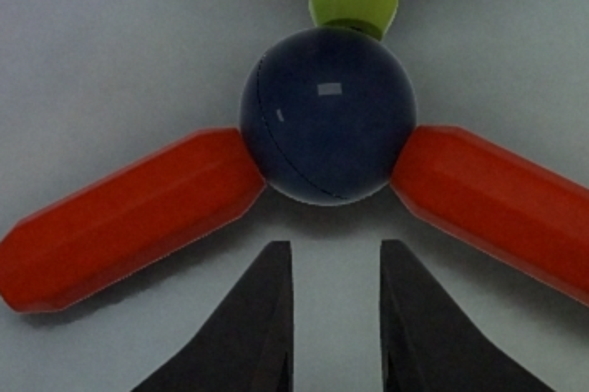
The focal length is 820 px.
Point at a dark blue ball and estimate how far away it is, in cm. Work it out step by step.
Pixel: (354, 125)
Edges: (284, 194), (366, 34)
Size in pixels = sqrt((366 - 284)**2 + (194 - 34)**2) = 180 px
Physical size ~ 3.3 cm
Depth = focal length * physical size / size in pixels = 820 * 3.3 / 180 = 15.0 cm
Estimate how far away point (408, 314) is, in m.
0.083
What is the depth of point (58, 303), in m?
0.148
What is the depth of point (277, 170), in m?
0.148
